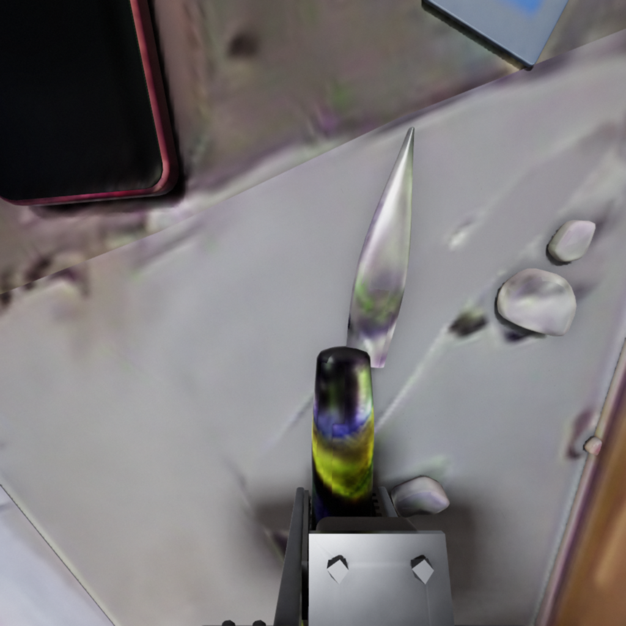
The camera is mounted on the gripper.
What distance separates the surface at 327,341 from the knife near 351,445?
About 5.5 cm.
In this picture, how far from the camera is the knife near 351,445?
The camera is 13.0 cm from the knife near 351,445.
What depth does the camera see the surface at 588,335 at?
Roughly 16.9 cm.
How far is the surface at 310,65 from where the picture was taken?
Maybe 13.4 cm.
What is the depth value of the surface at 480,398?
It's about 18.0 cm away.
